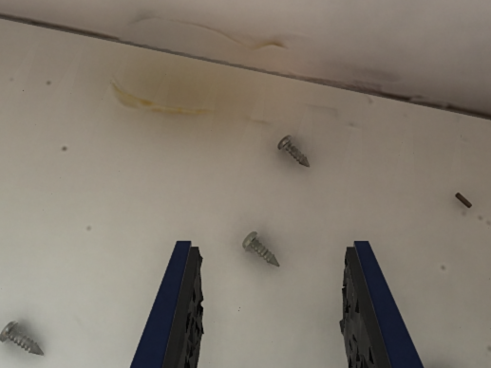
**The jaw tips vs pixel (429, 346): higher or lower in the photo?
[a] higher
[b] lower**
a

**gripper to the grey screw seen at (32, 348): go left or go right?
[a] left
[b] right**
a

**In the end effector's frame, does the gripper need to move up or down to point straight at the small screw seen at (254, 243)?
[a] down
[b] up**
a

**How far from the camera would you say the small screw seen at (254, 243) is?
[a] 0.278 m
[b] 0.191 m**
b

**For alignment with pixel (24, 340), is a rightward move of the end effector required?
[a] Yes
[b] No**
b

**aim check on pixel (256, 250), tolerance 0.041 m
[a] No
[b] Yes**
b

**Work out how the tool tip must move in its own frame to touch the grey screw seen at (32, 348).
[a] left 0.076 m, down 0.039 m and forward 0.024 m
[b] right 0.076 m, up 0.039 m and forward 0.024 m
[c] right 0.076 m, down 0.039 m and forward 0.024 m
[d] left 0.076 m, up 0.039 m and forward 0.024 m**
a

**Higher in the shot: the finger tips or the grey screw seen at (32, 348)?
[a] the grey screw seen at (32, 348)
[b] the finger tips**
b

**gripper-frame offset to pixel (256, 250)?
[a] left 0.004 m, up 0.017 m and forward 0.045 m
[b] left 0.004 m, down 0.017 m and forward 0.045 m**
b

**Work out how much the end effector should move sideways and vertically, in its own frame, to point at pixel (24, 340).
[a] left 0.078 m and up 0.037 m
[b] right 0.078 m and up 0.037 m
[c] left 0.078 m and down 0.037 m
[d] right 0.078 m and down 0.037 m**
c

